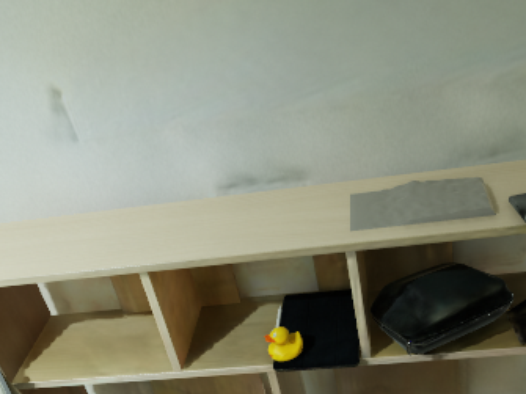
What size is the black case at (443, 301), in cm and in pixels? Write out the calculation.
True size ~ 24.4 cm
Opposite edges: (381, 329), (497, 277)
Size in pixels = sqrt((497 - 381)**2 + (329 - 277)**2) = 127 px
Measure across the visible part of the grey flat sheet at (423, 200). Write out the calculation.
True size ~ 25.2 cm
Opposite edges: (350, 209), (487, 194)
Size in pixels = sqrt((487 - 350)**2 + (209 - 194)**2) = 138 px
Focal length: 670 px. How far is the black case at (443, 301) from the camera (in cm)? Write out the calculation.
Depth = focal length * true size / size in pixels = 670 * 24.4 / 127 = 128.7 cm
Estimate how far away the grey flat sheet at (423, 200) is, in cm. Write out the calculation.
Depth = focal length * true size / size in pixels = 670 * 25.2 / 138 = 122.3 cm
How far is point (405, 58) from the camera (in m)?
1.275
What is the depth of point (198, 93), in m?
1.356
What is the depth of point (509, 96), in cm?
129.5
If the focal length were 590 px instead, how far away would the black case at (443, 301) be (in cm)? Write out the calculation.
Depth = focal length * true size / size in pixels = 590 * 24.4 / 127 = 113.4 cm
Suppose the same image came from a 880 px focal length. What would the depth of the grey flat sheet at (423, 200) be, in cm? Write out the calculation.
Depth = focal length * true size / size in pixels = 880 * 25.2 / 138 = 160.7 cm
